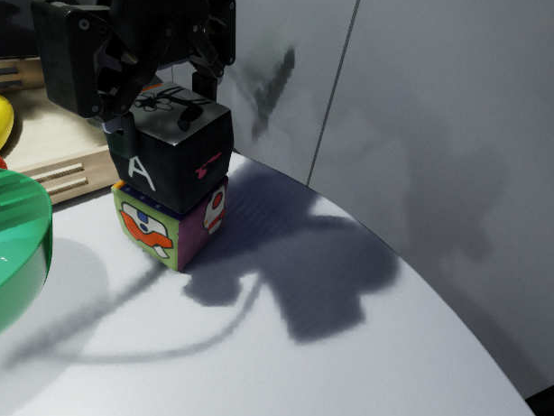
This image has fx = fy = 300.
1. distance from camera to pixel [293, 6]?
A: 37 inches
B: 18 inches
C: 9 inches
A
2. distance from camera to the colourful toy cube seen at [137, 216]?
A: 11 inches
B: 6 inches
A
3. distance from camera to pixel [266, 240]?
A: 14 inches
B: 10 inches
A
4. distance from camera to pixel [215, 66]?
A: 10 inches
B: 1 inch
C: 2 inches
D: 5 inches
A
5. distance from camera to pixel [24, 64]?
A: 35 inches
B: 19 inches
B
6. distance from camera to pixel [525, 261]?
A: 29 inches
B: 15 inches
C: 58 inches
D: 7 inches
A
